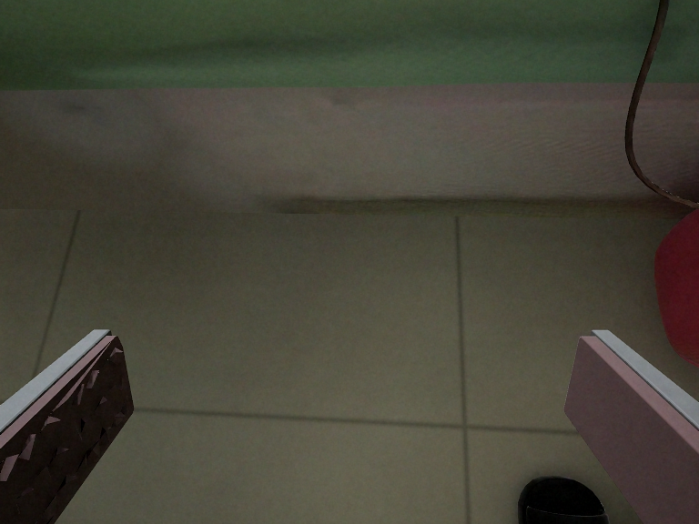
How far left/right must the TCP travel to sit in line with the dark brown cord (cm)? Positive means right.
+17
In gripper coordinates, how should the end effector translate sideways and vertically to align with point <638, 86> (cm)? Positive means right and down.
[+18, -7]
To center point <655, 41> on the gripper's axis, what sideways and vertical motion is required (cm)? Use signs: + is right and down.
[+17, -9]
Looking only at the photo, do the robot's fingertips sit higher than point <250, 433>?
yes
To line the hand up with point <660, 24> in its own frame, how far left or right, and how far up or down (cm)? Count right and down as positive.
[+17, -10]
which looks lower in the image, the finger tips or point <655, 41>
the finger tips
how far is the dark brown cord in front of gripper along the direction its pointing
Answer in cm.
19
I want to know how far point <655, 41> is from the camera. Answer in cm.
23
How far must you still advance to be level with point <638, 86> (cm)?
20
